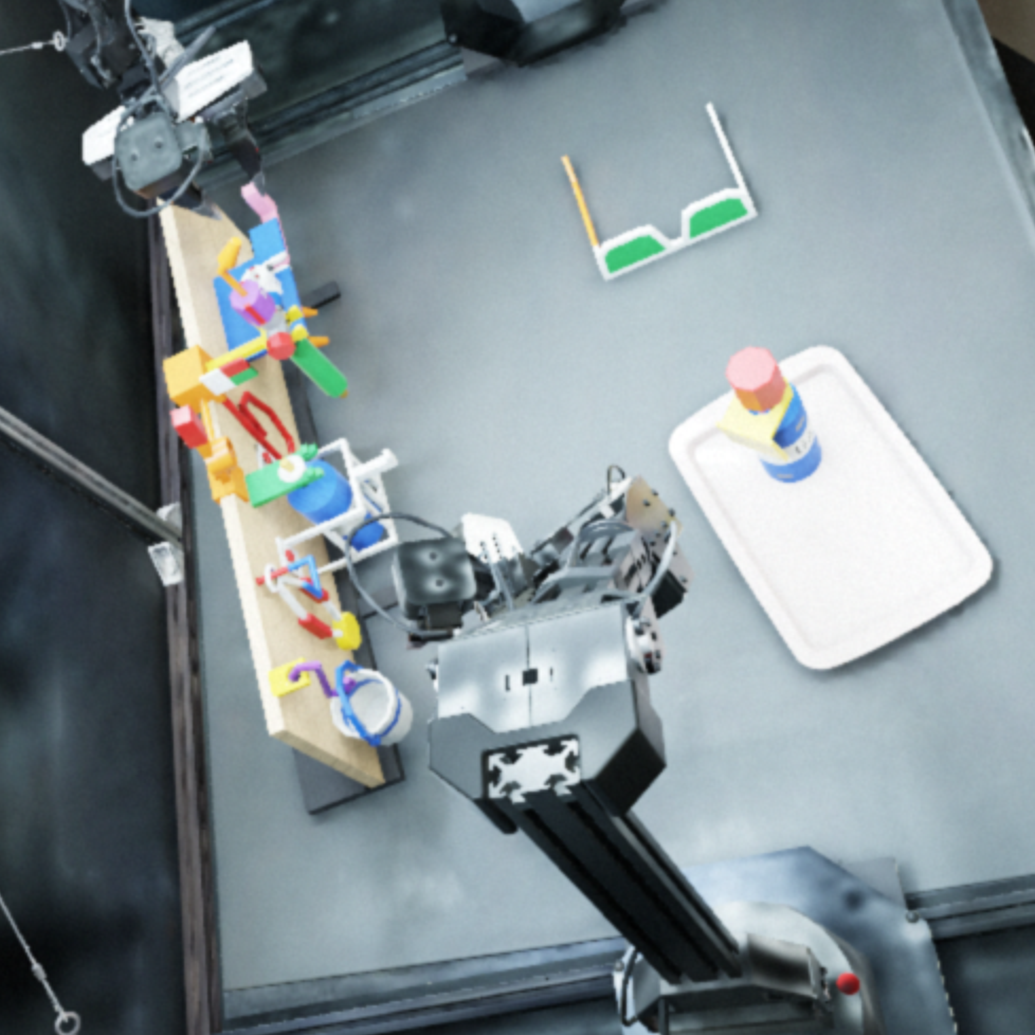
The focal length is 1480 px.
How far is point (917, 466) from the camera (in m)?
1.050
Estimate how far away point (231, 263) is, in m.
1.038
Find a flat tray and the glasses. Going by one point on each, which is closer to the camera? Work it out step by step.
Flat tray: pixel (864, 545), depth ≈ 105.6 cm
Glasses: pixel (720, 216), depth ≈ 119.3 cm
Comparison: 105.6 < 119.3
Answer: flat tray
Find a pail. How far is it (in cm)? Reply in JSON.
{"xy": [386, 705], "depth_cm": 113.3}
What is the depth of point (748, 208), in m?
1.190
